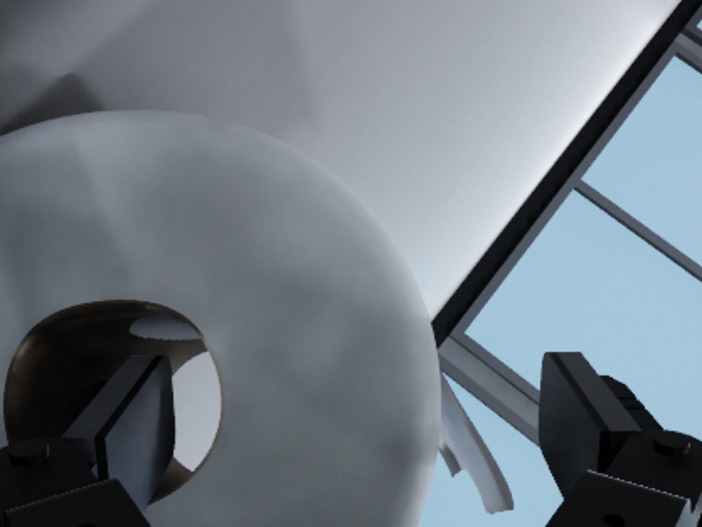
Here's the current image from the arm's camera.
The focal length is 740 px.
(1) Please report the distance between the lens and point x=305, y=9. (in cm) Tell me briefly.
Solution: 22.8cm.
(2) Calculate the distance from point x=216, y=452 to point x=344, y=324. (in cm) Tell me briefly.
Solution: Around 3.3cm, point to point.
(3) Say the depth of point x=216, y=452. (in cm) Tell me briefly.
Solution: 13.8cm from the camera.
